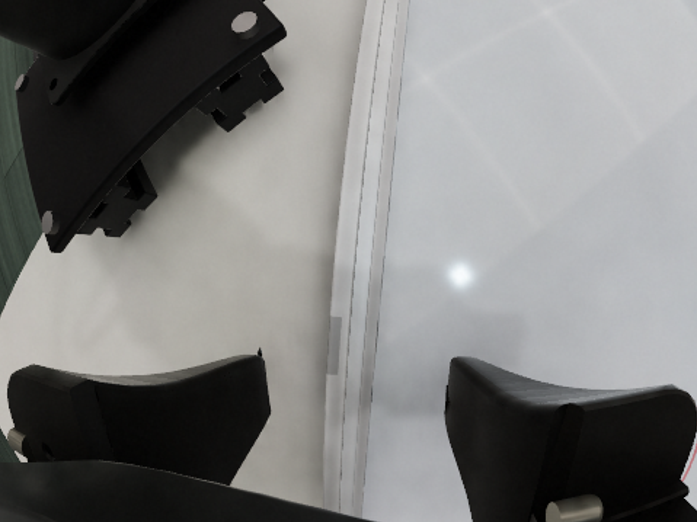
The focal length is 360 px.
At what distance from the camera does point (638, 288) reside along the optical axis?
0.373 ft

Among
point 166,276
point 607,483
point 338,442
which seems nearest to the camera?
point 607,483

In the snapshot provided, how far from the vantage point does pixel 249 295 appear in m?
0.142

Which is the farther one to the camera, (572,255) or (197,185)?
(197,185)

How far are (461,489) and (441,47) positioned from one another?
0.184m

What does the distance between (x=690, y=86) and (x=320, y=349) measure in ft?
0.733

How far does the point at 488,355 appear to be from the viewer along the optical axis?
123 millimetres

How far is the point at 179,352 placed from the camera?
14.8 centimetres

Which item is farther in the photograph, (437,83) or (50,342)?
(50,342)

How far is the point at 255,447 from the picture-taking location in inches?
5.78

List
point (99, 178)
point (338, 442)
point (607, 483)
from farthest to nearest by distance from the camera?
point (338, 442)
point (99, 178)
point (607, 483)

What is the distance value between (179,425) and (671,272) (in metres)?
0.185

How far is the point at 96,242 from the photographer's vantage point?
15.1 centimetres

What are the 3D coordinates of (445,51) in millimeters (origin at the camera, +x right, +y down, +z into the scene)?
(36, -82, 118)

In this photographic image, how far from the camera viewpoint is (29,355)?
16.4 centimetres

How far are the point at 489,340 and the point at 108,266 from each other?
6.98 inches

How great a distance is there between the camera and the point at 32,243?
1032mm

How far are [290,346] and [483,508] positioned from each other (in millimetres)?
102

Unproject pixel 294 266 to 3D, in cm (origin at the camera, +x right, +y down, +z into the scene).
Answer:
(-2.1, 0.2, 14.0)

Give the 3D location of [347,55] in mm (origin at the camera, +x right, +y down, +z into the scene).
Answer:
(-3, -86, 133)

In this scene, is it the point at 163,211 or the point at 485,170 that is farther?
the point at 163,211

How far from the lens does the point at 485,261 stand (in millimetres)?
121

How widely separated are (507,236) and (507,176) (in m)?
0.022
